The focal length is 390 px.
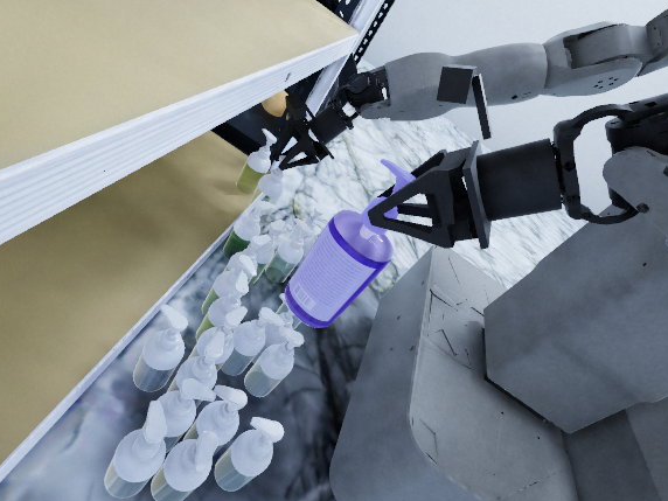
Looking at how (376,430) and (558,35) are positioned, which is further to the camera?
(558,35)

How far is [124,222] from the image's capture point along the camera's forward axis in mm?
701

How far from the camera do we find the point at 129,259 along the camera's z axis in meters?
0.655

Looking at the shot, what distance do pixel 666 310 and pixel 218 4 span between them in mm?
629

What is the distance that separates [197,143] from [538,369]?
878 mm

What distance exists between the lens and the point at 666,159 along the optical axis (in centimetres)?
24.5

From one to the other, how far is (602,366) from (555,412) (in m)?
0.114

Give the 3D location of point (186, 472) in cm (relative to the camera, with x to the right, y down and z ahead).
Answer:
(-17.1, 25.6, 45.6)

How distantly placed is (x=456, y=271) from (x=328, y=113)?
40.0 centimetres

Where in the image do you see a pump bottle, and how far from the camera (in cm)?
(231, 467), 51.8 cm

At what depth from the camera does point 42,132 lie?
0.630 ft

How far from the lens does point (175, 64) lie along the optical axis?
31.2cm

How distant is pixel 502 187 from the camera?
30.4cm

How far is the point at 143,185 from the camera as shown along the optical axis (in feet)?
2.579

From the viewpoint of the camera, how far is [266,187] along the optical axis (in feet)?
2.653

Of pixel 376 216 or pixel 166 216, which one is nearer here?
pixel 376 216

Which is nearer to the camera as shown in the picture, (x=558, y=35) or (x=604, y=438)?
(x=604, y=438)

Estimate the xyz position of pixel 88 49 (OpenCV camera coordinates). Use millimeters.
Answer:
(-167, -136, 261)
